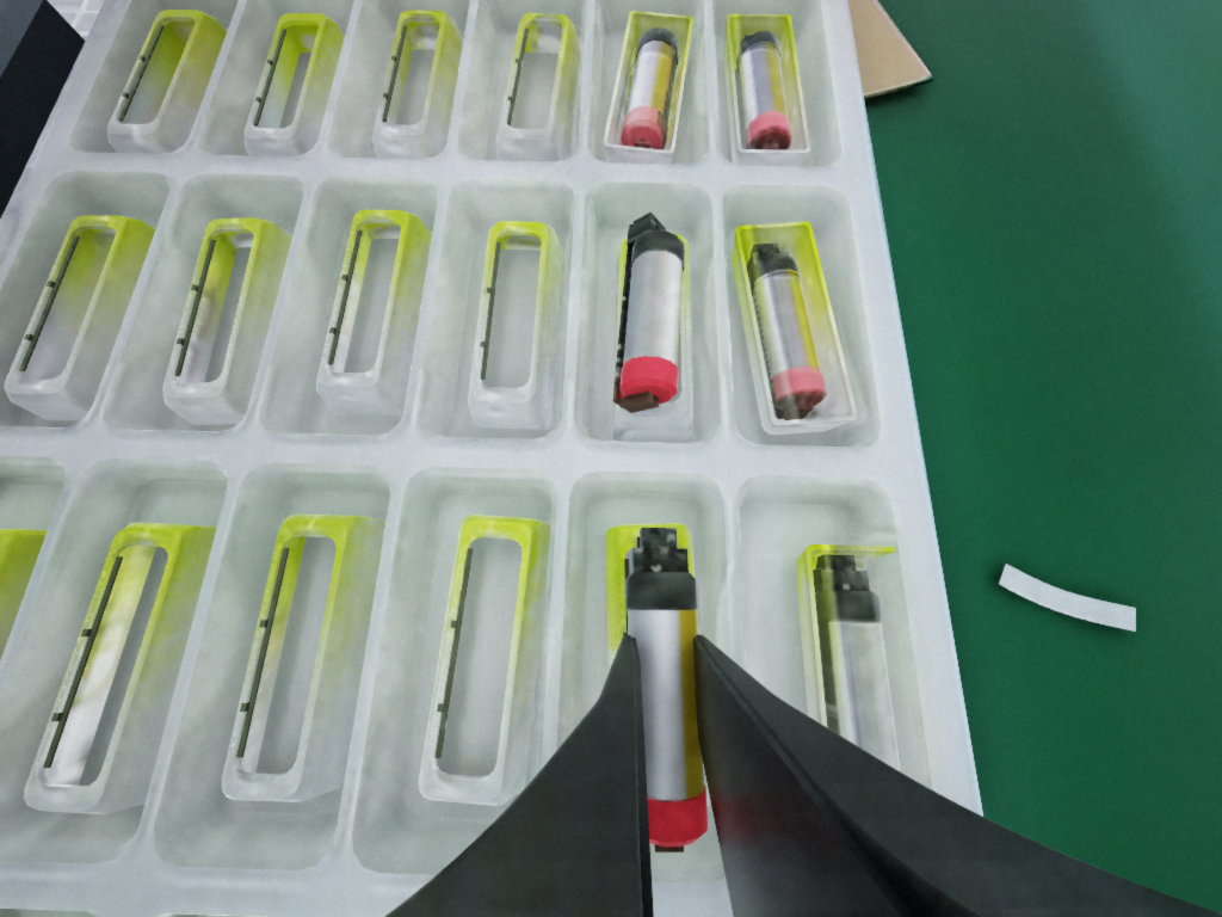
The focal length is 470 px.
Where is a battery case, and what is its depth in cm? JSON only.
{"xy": [765, 252], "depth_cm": 17.3}
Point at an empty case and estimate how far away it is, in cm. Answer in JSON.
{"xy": [351, 588], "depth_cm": 13.7}
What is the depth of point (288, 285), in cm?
16.2
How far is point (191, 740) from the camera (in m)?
0.125
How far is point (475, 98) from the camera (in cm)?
19.5
